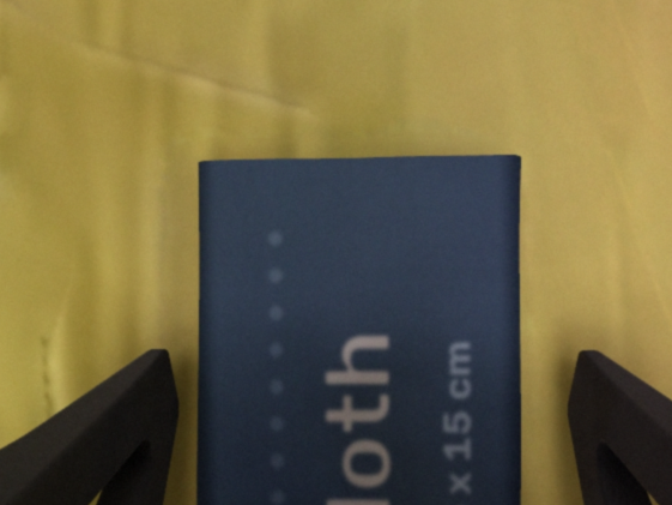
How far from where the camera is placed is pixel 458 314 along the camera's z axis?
0.124m

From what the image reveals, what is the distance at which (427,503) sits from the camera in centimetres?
12.1

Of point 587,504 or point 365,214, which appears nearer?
point 587,504

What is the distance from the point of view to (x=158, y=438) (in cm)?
10.8

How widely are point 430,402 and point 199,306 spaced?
0.151ft

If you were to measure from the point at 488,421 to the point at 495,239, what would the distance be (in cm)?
3.3

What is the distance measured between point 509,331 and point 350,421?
3.3 centimetres

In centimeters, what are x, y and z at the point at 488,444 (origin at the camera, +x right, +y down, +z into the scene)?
(2.7, 3.5, 12.2)

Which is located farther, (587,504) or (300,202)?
(300,202)

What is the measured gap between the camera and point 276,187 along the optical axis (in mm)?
126

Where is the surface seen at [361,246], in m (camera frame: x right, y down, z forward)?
(0.005, -0.001, 0.125)

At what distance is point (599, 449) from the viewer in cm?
10.1

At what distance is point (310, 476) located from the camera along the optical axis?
0.401ft

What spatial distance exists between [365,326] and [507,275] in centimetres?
2.8

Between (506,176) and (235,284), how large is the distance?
5.4cm

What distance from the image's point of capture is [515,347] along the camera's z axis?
12.3 centimetres

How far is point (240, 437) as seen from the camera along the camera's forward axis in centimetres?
12.3

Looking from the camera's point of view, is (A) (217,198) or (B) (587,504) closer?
(B) (587,504)

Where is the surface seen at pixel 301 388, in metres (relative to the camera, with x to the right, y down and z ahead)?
(-0.006, 0.025, 0.123)

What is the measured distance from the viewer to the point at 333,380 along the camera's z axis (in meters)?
0.124
